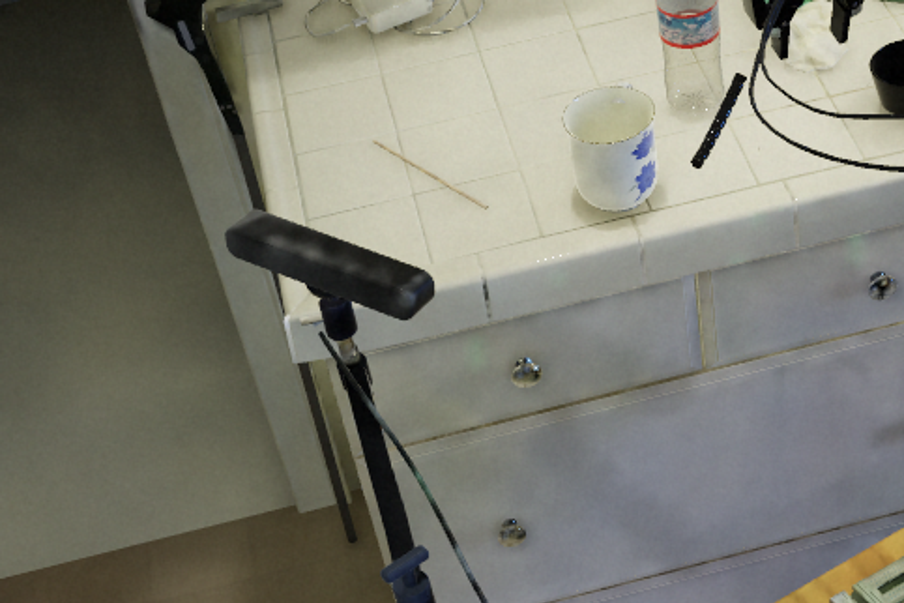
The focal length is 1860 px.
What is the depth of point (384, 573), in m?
1.240
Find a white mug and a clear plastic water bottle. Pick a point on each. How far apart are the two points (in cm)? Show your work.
White mug: pixel (618, 152), depth ~ 177.5 cm
Clear plastic water bottle: pixel (689, 23), depth ~ 184.7 cm
Gap in the image plane ~ 15.3 cm
Depth gap = 184.7 - 177.5 = 7.2 cm
Total distance = sqrt(gap in the image plane**2 + depth gap**2) = sqrt(15.3**2 + 7.2**2) = 16.9 cm
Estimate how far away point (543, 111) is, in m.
1.977
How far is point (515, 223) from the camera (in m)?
1.850
